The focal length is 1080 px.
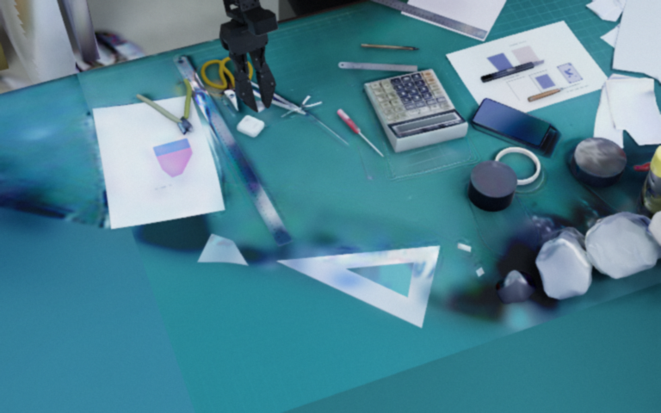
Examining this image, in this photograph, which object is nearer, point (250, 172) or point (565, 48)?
point (250, 172)

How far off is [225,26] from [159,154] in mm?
292

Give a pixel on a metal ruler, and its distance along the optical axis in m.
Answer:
[448,21], 2.443 m

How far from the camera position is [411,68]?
2355mm

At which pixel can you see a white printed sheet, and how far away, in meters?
(569,58), 2.390 meters

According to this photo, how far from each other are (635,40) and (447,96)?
0.48 meters

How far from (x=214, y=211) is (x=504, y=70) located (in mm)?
716

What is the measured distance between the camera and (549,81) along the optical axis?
2.35 metres

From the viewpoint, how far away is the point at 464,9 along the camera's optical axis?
97.30 inches

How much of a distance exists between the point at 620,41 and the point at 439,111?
0.48m

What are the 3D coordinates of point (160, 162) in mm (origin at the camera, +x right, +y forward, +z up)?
(-341, 2176, 89)

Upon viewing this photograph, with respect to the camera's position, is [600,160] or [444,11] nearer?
[600,160]

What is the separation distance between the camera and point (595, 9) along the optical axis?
8.141ft

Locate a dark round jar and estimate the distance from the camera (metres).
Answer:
(583,175), 2.162 metres

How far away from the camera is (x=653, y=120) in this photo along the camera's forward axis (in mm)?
2284

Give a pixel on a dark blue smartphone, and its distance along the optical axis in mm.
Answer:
(508, 127), 2249 mm

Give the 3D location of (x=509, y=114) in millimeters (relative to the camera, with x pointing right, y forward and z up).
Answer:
(374, 2271, 192)

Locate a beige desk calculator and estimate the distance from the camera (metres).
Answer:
[413,100], 2.272 metres

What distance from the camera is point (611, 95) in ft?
7.61

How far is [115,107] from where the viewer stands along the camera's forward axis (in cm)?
225.7

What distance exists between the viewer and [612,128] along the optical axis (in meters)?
2.27
